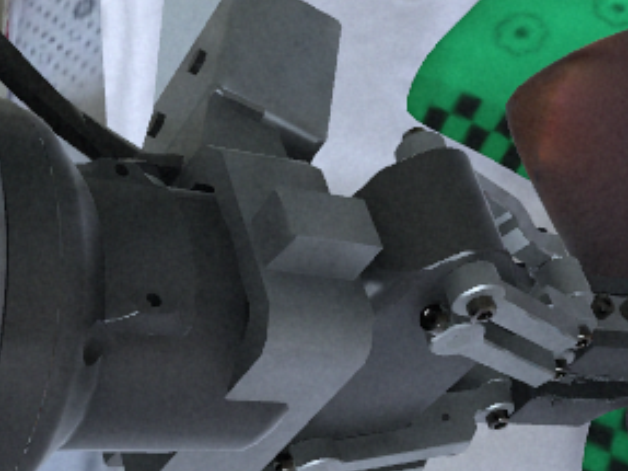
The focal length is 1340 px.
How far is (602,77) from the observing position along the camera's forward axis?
40.4cm

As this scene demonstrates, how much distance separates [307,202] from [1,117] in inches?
2.07

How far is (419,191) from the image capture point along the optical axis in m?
0.246

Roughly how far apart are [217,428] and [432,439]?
6.8 cm

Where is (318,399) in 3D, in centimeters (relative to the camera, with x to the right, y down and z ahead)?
(0.1, 3.0, 24.5)

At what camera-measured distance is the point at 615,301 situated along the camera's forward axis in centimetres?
30.4

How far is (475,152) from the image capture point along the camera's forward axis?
0.500 meters

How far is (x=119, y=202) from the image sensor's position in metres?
0.226

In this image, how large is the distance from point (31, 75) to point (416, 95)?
0.828 ft

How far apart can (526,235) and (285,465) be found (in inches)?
2.73

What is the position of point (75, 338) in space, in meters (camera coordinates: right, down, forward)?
(-0.036, 0.016, 0.205)

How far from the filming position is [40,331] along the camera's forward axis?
200 mm

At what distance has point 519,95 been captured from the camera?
0.409 m

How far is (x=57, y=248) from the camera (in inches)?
8.00

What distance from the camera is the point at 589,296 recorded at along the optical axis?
11.03 inches

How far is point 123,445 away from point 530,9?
12.58 inches

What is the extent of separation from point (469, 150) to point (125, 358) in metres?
0.299

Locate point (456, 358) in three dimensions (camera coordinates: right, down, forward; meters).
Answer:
(0.029, 0.025, 0.270)
